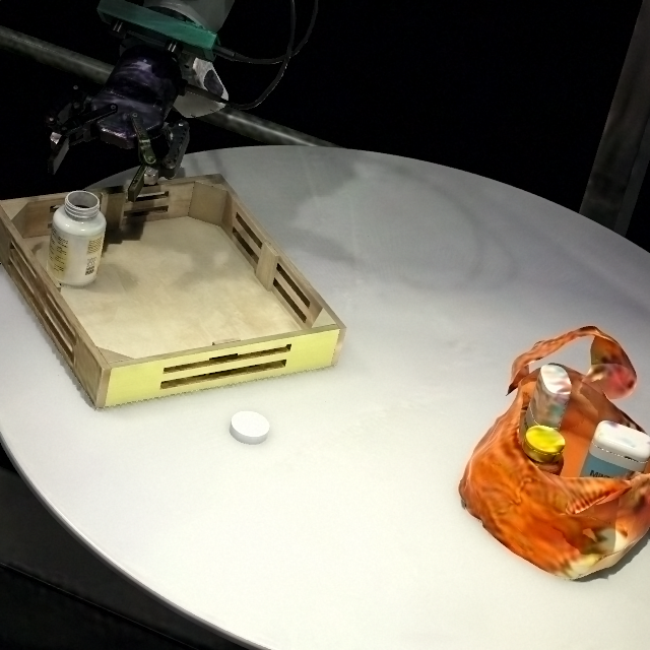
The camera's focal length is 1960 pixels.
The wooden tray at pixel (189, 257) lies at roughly 219 centimeters from the camera.
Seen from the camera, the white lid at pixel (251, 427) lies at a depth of 196 centimeters.
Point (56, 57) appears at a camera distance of 285 centimeters.
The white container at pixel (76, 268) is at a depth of 208 centimeters.
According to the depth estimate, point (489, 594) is 185 centimeters from the camera.
